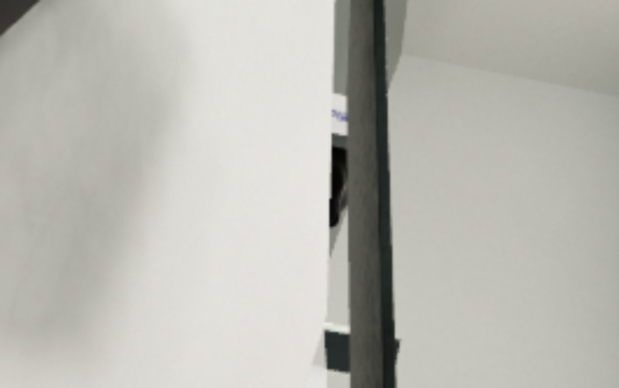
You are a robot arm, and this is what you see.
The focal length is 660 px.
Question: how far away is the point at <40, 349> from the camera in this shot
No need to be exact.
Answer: ~0.27m.

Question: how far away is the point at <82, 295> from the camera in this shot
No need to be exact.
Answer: ~0.29m.

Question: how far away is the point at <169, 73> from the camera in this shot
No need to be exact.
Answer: ~0.32m.

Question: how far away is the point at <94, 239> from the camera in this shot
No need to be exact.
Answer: ~0.29m.

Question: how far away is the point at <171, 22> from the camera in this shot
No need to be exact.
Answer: ~0.31m.

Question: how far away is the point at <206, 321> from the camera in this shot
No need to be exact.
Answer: ~0.47m.

